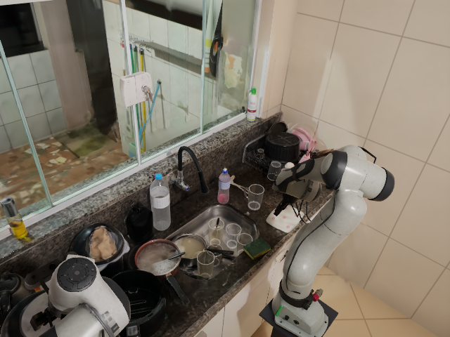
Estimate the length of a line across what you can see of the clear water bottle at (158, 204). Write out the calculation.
Physical span ≈ 8.6 cm
Edges: (151, 205), (170, 204)
Apparent span = √((170 − 151)² + (205 − 204)²) = 19 px
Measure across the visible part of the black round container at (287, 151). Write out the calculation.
Physical span ≈ 20.5 cm
Edges: (265, 143), (299, 149)
Apparent span = √((299 − 265)² + (149 − 143)²) = 35 px
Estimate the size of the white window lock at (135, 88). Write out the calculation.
Physical span ≈ 12.5 cm
Edges: (132, 74), (139, 103)
Apparent span = √((139 − 132)² + (103 − 74)²) = 30 px
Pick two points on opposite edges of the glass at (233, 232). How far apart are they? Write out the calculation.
Physical span ≈ 13.2 cm
Edges: (233, 223), (233, 248)
Apparent span = 248 − 223 = 25 px
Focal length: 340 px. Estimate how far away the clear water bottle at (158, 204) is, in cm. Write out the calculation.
Depth = focal length × physical span ÷ apparent span = 340 × 8.6 ÷ 19 = 153.9 cm
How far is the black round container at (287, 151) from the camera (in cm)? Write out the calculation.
Depth = focal length × physical span ÷ apparent span = 340 × 20.5 ÷ 35 = 199.1 cm
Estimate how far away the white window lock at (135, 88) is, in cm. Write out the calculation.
Depth = focal length × physical span ÷ apparent span = 340 × 12.5 ÷ 30 = 141.7 cm
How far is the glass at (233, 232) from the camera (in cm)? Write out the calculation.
Depth = focal length × physical span ÷ apparent span = 340 × 13.2 ÷ 25 = 179.5 cm
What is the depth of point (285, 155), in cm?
199.2
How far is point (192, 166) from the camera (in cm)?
179.7
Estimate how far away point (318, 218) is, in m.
1.042
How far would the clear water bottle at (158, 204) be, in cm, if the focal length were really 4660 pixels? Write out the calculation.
Depth = focal length × physical span ÷ apparent span = 4660 × 8.6 ÷ 19 = 2109.3 cm
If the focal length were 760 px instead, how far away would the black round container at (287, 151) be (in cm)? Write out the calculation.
Depth = focal length × physical span ÷ apparent span = 760 × 20.5 ÷ 35 = 445.1 cm
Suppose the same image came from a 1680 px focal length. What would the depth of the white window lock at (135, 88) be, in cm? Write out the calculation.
Depth = focal length × physical span ÷ apparent span = 1680 × 12.5 ÷ 30 = 700.0 cm
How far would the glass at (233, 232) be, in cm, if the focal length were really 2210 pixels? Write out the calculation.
Depth = focal length × physical span ÷ apparent span = 2210 × 13.2 ÷ 25 = 1166.9 cm
